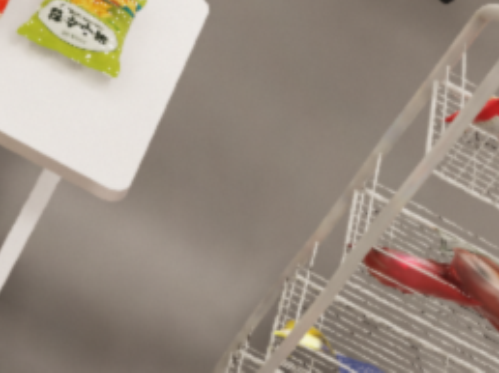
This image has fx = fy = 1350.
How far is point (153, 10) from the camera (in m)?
2.328
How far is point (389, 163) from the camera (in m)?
3.671
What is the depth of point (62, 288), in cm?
278.6
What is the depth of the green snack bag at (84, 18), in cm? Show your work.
Real span ≈ 14.3 cm
Opposite edges: (42, 0), (125, 36)
Span in the image = √((125 - 42)² + (36 - 0)²) = 90 px
Depth = focal length · real span / span in the image = 1350 · 14.3 / 90 = 214.5 cm
